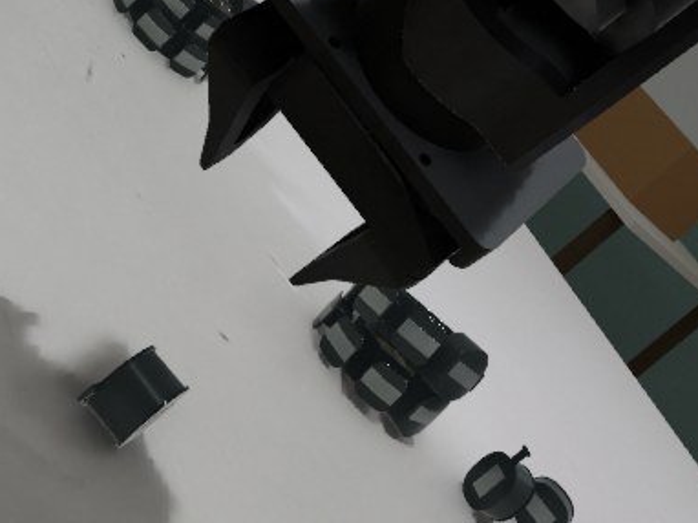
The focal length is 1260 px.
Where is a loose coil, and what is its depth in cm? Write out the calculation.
Position in the image: (501, 496)
Edges: (464, 494), (533, 478)
Apparent size = √((533 - 464)² + (494 - 478)²) = 71 px
Real size ≈ 3.8 cm
Distance = focal length × real size / apparent size = 1260 × 3.8 / 71 = 67.4 cm
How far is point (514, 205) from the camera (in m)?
0.354
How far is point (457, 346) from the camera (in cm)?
64.2
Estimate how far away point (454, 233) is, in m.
0.341
